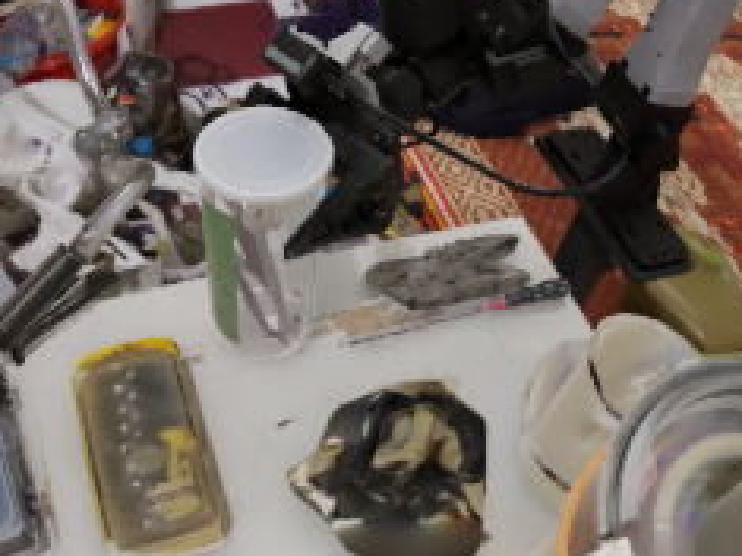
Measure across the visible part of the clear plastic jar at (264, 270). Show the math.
Physical size ≈ 7.8 cm
Edge pixels: (208, 270), (318, 270)
Size in the image = 318 − 208 = 110 px
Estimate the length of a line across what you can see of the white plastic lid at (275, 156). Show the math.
Physical size ≈ 8.7 cm
Edge pixels: (193, 156), (331, 156)
Size in the image = 331 − 193 = 138 px
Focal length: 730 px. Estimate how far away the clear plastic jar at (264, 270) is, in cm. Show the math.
Depth = focal length × physical size / size in the image = 730 × 7.8 / 110 = 51.8 cm
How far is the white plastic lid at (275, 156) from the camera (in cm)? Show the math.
Depth = focal length × physical size / size in the image = 730 × 8.7 / 138 = 46.0 cm
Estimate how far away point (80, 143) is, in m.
0.707
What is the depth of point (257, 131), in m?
0.452
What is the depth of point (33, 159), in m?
0.846
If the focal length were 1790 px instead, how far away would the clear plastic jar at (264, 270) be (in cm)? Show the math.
Depth = focal length × physical size / size in the image = 1790 × 7.8 / 110 = 126.9 cm
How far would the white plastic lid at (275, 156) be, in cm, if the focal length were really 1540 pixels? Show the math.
Depth = focal length × physical size / size in the image = 1540 × 8.7 / 138 = 97.1 cm
